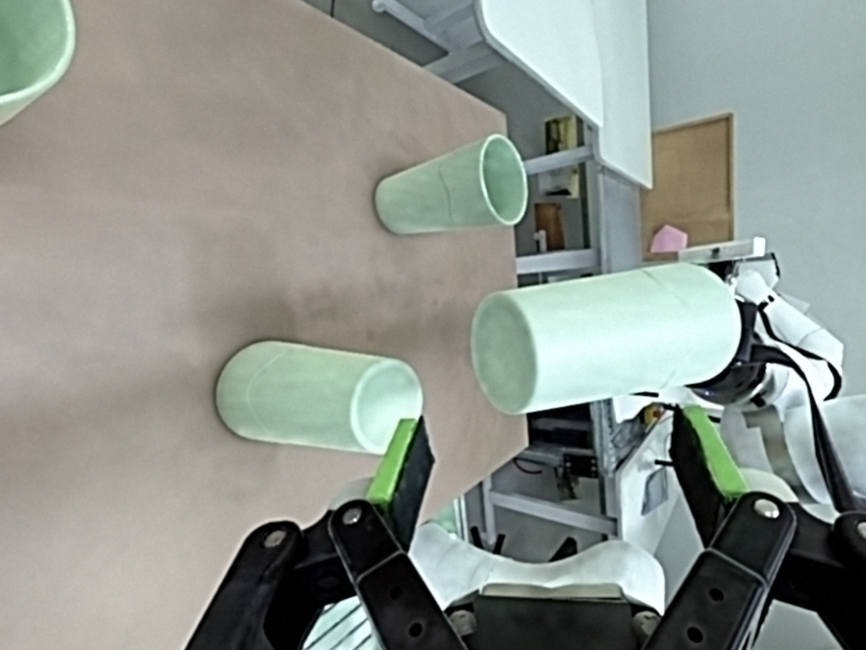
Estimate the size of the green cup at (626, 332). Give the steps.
Actual size ≈ 17.3 cm
Edge pixels: (472, 358), (738, 314)
Apparent size = √((738 − 472)² + (358 − 314)²) = 270 px
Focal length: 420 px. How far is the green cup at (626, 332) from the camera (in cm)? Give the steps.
Distance from the camera = focal length × actual size / apparent size = 420 × 17.3 / 270 = 26.9 cm
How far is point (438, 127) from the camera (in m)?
0.588
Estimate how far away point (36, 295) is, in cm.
26.7
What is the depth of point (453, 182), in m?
0.417
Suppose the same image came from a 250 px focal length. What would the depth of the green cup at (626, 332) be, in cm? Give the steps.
Distance from the camera = focal length × actual size / apparent size = 250 × 17.3 / 270 = 16.0 cm
